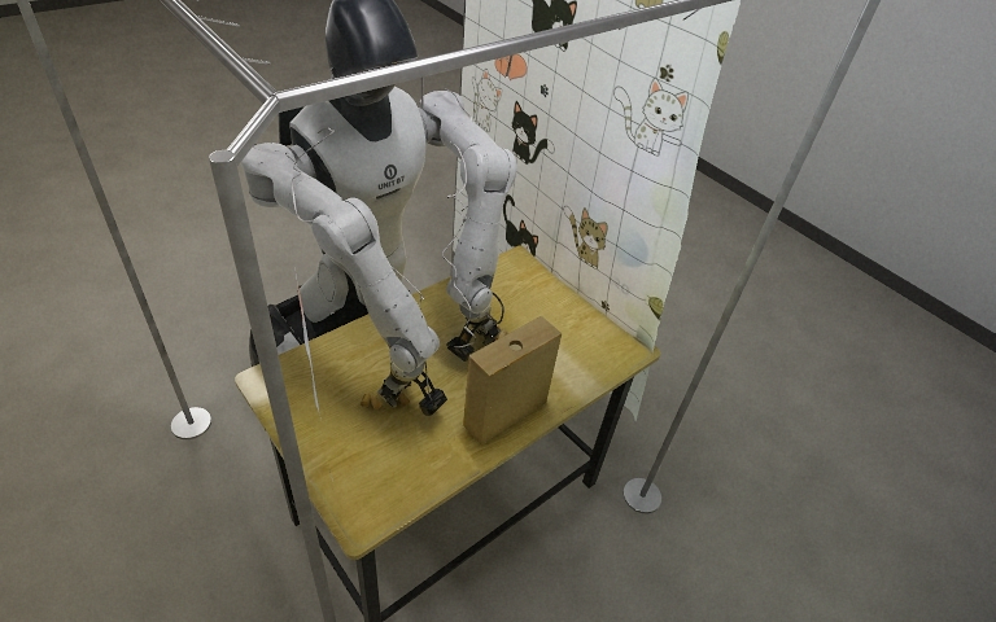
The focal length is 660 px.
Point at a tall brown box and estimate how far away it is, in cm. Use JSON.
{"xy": [493, 373], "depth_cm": 145.0}
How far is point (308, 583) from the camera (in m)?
2.078
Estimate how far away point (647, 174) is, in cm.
163.6
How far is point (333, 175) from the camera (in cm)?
153.5
